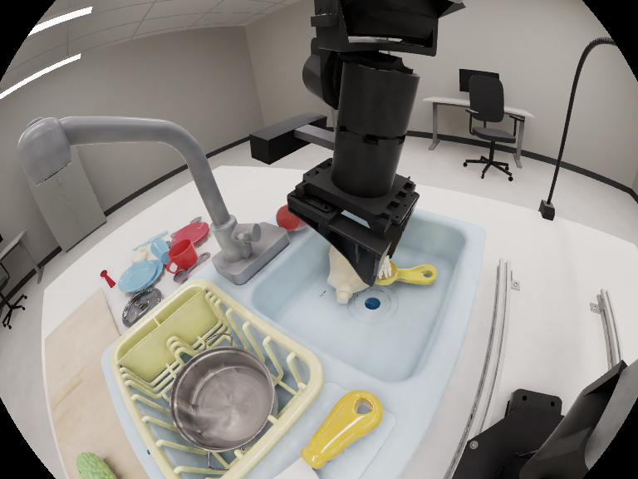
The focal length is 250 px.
[request] Is pixel (504, 289) further away from the camera than the blue plate at (142, 270)?
[reply] No.
[request] Tell me the distance from the viewpoint to pixel (407, 297). Report lengths in metres.
[reply] Roughly 0.264m.
[request] Measure the straight-line distance from the blue plate at (142, 270) to the red mug at (181, 254). Report lengths in metres.
[reply] Roughly 0.140m.
[request] The yellow dish rack at (188, 324) is how far from the camera (metres)?
[reply] Roughly 0.215m.
[request] Find the distance between the yellow brush at (416, 275) and the camera. Report lengths in metres.
[reply] Roughly 0.272m.
